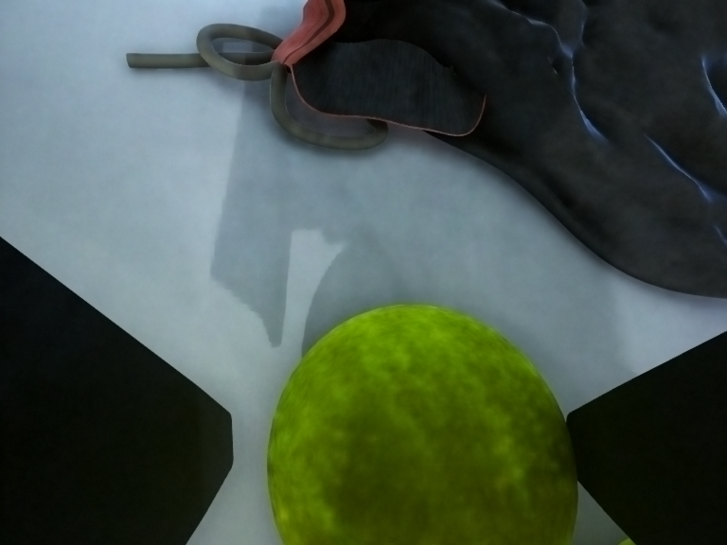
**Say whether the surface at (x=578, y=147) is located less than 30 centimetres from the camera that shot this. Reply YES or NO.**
YES.

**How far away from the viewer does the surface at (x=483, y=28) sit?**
~12.7 centimetres.

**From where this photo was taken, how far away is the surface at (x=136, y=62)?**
~15.0 centimetres.

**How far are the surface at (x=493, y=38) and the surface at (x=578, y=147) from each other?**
~5.5 centimetres.

